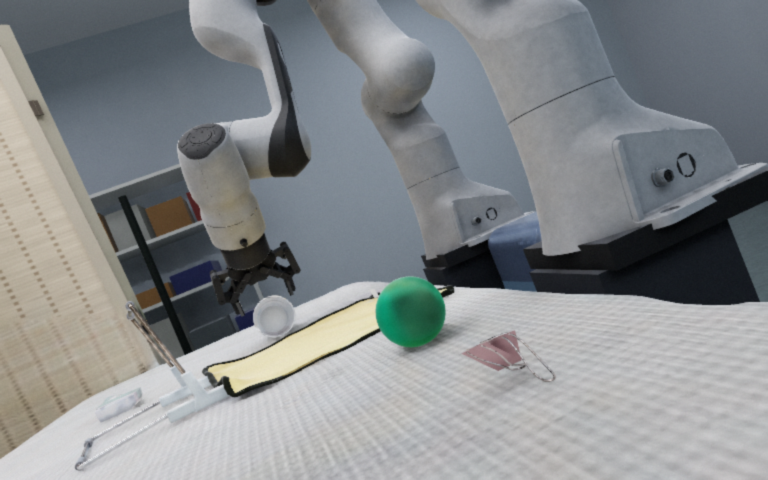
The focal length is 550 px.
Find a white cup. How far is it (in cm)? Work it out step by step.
Location: (276, 318)
Edge pixels: (259, 302), (288, 331)
Span in the image = sqrt((288 - 259)**2 + (331 - 302)**2) = 41 px
Physical span ~ 7.4 cm
Depth = focal length * physical span / span in the image = 550 * 7.4 / 41 = 99.3 cm
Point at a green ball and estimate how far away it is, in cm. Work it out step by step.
Location: (411, 303)
Edge pixels: (410, 276), (410, 347)
Span in the image = 347 - 276 = 71 px
Physical span ~ 6.1 cm
Depth = focal length * physical span / span in the image = 550 * 6.1 / 71 = 47.3 cm
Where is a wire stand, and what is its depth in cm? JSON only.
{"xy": [175, 413], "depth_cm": 57.8}
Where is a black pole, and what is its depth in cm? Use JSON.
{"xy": [144, 250], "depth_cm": 215.5}
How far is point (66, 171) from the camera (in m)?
1.383
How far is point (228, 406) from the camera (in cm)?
55.4
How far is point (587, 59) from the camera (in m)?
0.502
